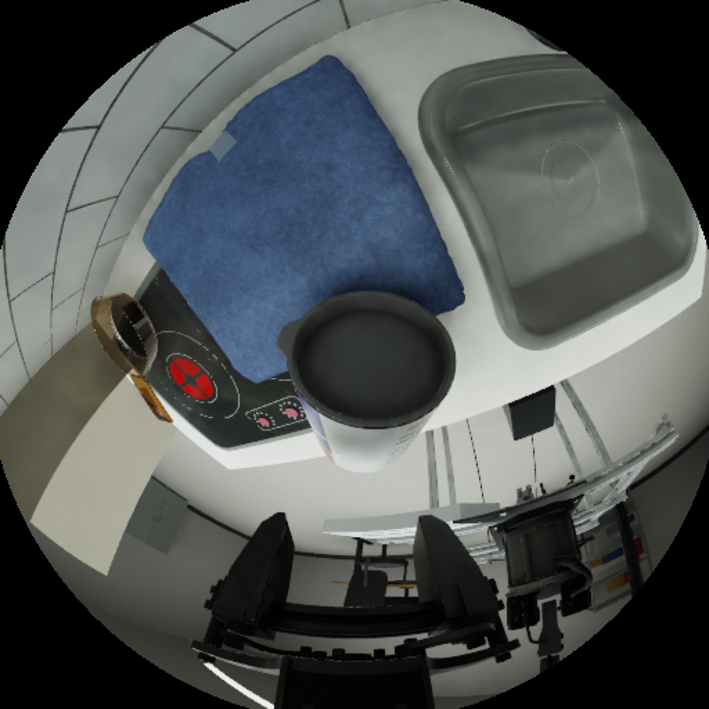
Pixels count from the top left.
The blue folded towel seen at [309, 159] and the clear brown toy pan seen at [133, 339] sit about 23 centimeters from each other.
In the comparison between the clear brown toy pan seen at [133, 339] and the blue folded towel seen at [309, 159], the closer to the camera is the blue folded towel.
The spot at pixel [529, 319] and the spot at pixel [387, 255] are 12 centimeters apart.
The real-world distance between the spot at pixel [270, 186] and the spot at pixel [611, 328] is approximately 25 centimeters.
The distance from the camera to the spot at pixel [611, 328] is 13 centimeters.
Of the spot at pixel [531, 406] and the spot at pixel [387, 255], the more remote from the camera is the spot at pixel [531, 406].
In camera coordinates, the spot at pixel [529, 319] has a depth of 15 centimeters.
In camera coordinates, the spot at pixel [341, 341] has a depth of 11 centimeters.
